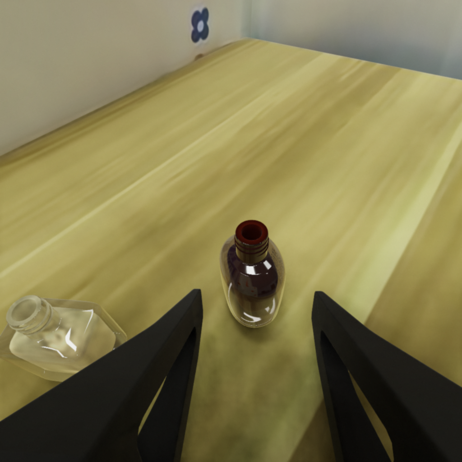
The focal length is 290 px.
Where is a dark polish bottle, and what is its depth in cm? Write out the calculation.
Position in the image: (256, 266)
Opposite edges: (221, 280), (285, 267)
Size in pixels = √((285 - 221)² + (280 - 267)²) = 65 px
True size ≈ 2.6 cm
Depth = focal length · true size / size in pixels = 290 · 2.6 / 65 = 11.6 cm
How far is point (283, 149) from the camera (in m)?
0.226
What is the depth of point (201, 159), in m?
0.223
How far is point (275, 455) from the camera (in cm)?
10.5
